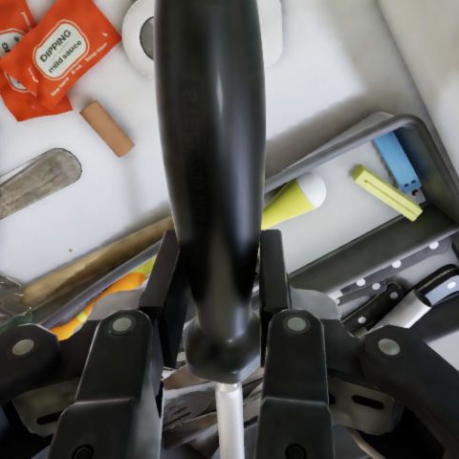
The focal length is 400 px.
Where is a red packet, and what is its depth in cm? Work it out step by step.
Location: (54, 58)
Endpoints: (23, 86), (99, 9)
Size in the image = √((99 - 23)² + (86 - 9)²) = 108 px
Actual size ≈ 7.6 cm
Depth = focal length × actual size / size in the image = 400 × 7.6 / 108 = 28.1 cm
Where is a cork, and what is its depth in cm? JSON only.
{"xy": [110, 127], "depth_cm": 29.2}
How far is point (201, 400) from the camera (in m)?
0.44
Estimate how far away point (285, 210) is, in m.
0.30
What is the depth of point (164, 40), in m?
0.08
